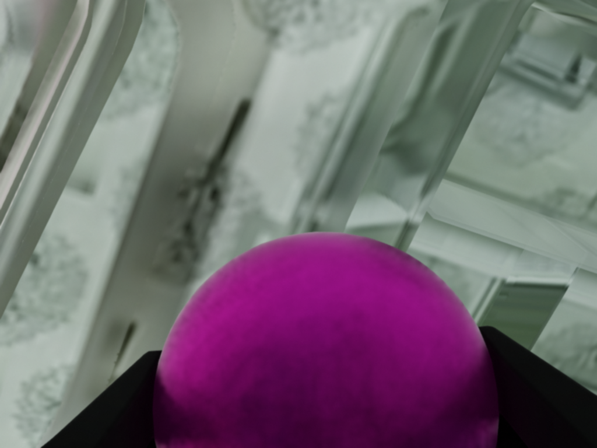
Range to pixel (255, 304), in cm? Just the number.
9.2
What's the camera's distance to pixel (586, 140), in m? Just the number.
0.235
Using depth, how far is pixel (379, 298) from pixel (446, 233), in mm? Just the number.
156
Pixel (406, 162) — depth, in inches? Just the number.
7.9
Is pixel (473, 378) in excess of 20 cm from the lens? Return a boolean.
false
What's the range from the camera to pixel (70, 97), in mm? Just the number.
131
